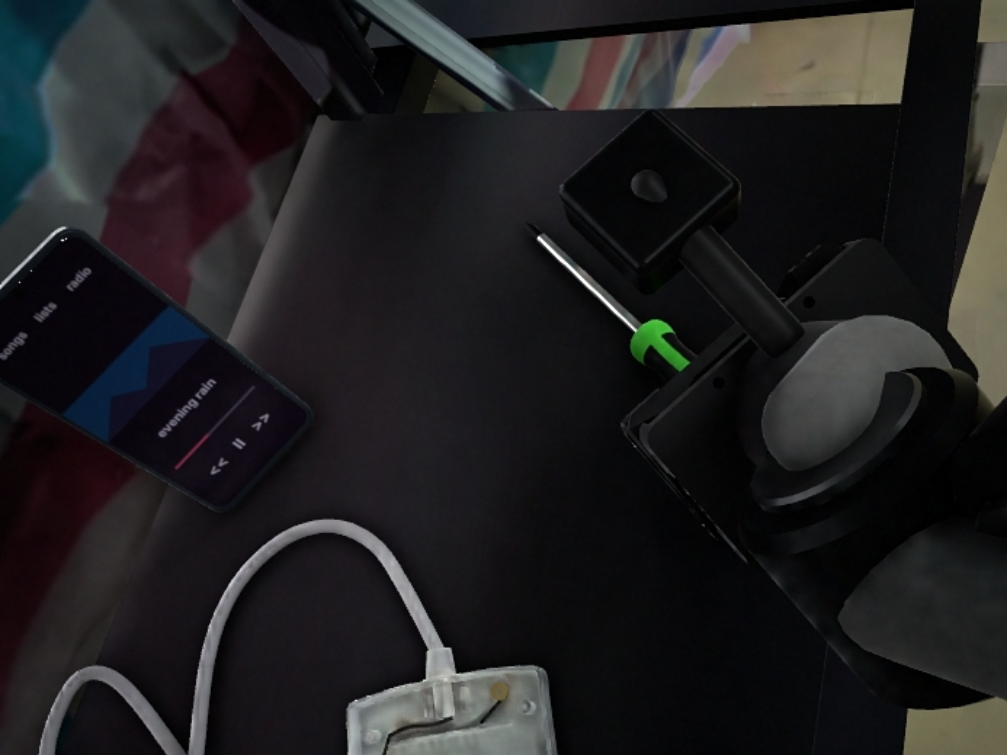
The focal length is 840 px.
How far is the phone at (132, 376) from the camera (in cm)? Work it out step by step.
True span ≈ 15.4 cm
Edges: (6, 278), (261, 478)
Apparent span = √((261 − 6)² + (478 − 278)²) = 324 px
Distance = focal length × true span / apparent span = 840 × 15.4 / 324 = 39.9 cm
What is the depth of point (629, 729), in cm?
35.8
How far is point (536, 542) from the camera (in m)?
0.403
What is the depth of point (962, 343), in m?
1.109
